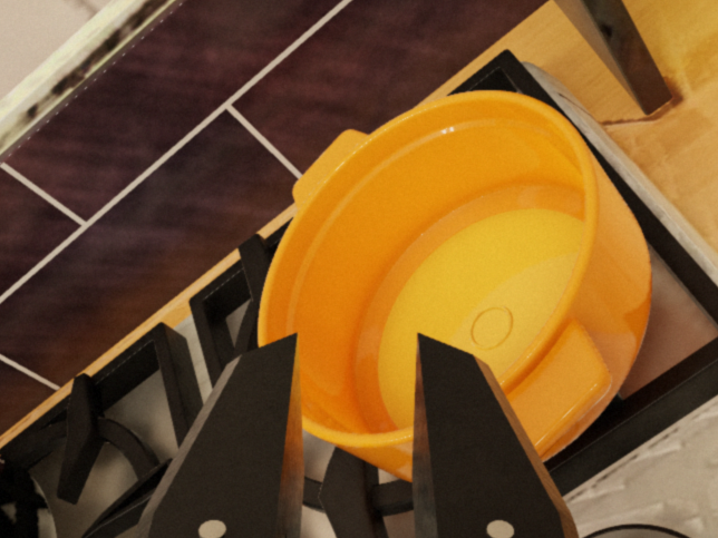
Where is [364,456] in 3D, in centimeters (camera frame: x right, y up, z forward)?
(0.1, -4.1, 20.7)

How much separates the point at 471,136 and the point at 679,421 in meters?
0.086

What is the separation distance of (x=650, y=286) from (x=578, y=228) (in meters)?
0.034

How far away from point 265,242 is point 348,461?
10.0 centimetres

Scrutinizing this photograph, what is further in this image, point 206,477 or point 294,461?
point 294,461

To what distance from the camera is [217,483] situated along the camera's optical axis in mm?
96

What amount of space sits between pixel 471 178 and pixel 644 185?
0.174 ft

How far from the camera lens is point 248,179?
368 millimetres

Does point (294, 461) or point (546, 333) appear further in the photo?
point (546, 333)

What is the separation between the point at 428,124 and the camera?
24.3cm

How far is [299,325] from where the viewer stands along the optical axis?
0.245 meters

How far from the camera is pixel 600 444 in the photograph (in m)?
0.220

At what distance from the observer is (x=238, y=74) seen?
0.338m

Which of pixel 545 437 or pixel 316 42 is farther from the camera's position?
pixel 316 42

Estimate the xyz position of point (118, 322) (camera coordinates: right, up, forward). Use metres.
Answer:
(-0.099, -0.022, 0.393)

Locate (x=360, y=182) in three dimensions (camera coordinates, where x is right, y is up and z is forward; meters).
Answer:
(0.000, 0.023, 0.253)

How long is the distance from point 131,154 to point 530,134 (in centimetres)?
17.0

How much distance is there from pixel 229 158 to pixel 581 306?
0.663 ft

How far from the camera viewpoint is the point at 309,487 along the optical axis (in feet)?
0.845

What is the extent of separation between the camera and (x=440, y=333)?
0.821ft

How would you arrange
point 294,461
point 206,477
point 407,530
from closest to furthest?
point 206,477 → point 294,461 → point 407,530

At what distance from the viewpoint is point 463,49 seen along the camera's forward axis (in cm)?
36.0

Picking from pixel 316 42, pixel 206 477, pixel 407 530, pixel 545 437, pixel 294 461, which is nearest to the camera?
pixel 206 477
